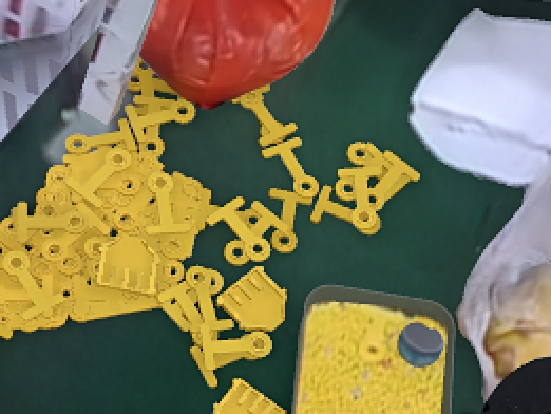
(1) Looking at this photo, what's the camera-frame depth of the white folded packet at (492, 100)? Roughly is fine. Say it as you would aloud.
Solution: Four feet
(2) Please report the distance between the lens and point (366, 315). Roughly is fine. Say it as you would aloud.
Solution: Four feet
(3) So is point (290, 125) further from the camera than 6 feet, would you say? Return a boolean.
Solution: False
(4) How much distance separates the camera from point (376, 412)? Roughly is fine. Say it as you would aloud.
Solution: Four feet
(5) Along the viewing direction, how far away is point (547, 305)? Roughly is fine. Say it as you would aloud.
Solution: Four feet
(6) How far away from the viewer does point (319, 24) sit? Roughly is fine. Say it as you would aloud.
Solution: Four feet
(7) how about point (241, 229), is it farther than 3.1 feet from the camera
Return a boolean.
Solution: True
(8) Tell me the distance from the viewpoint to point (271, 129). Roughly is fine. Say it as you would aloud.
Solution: Four feet
